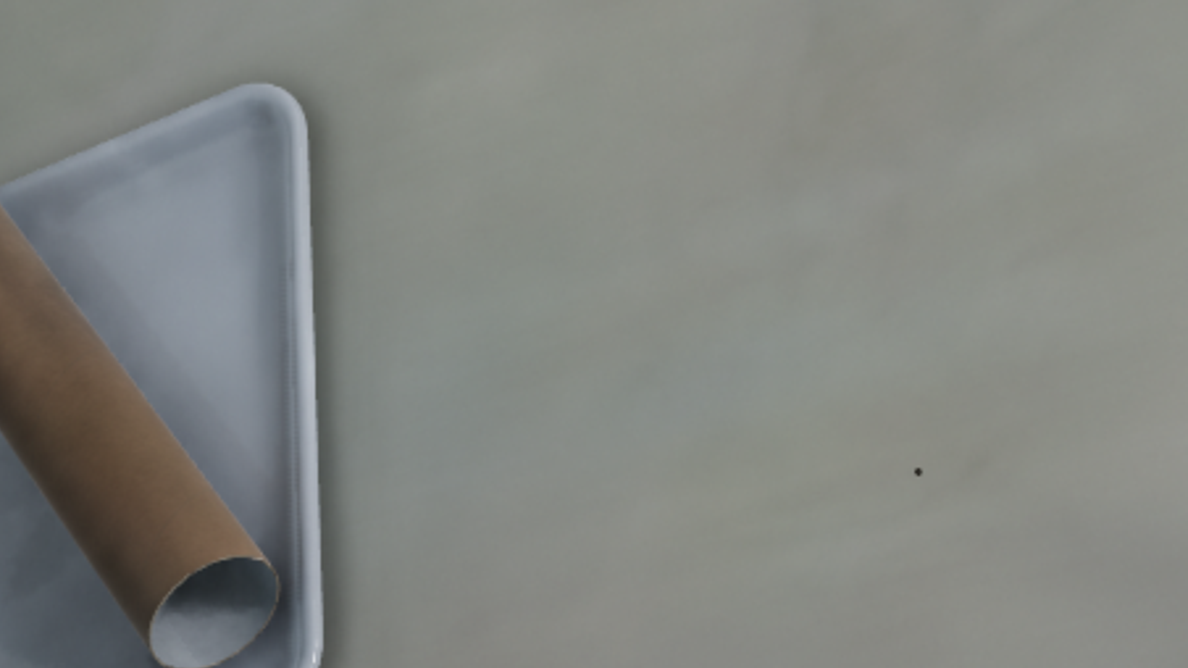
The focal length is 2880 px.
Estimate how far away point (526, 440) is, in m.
0.97
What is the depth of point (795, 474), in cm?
90.1
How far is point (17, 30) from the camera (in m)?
1.23
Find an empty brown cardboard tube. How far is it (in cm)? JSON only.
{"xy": [177, 519], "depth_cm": 97.5}
